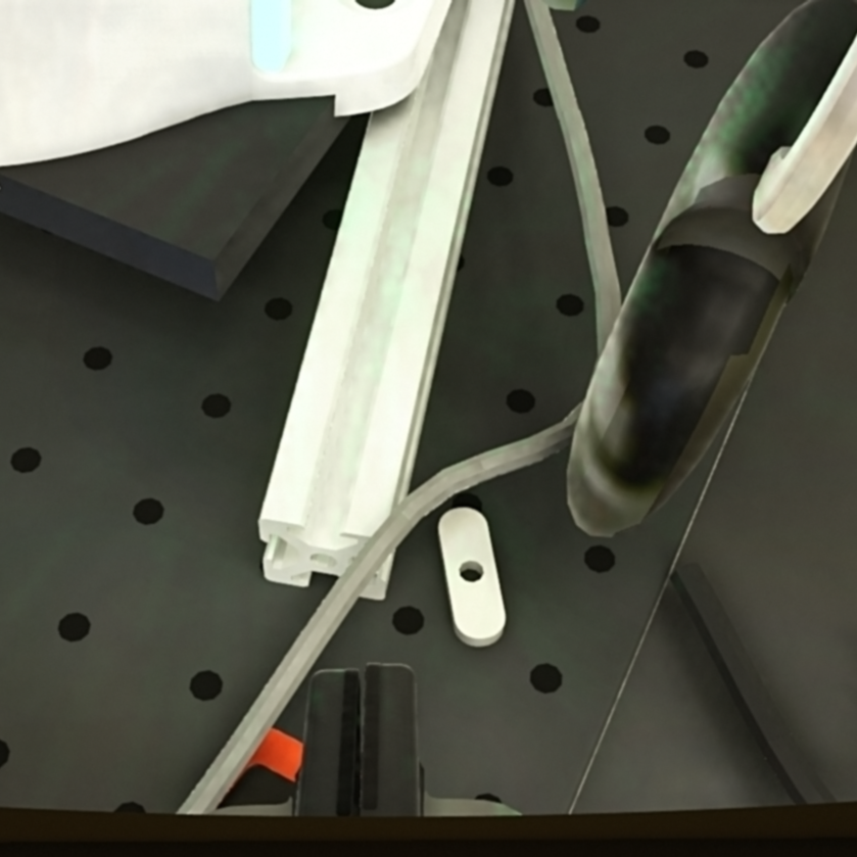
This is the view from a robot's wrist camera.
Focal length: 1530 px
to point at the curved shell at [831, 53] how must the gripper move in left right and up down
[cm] 5.6 to the right, then 8.4 up
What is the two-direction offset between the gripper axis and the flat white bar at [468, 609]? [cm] 1.6 to the right, then 1.2 down
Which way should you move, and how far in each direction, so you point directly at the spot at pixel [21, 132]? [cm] 6.1 to the left, then 6.0 up
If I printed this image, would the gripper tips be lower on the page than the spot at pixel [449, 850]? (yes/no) no
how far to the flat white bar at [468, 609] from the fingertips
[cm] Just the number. 6.1
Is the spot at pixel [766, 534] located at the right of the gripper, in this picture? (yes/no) yes
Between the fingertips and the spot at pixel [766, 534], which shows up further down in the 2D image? the fingertips
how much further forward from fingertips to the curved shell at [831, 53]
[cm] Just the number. 1.6
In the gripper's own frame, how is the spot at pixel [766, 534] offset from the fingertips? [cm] 7.3 to the right, then 1.1 down, then 8.5 forward
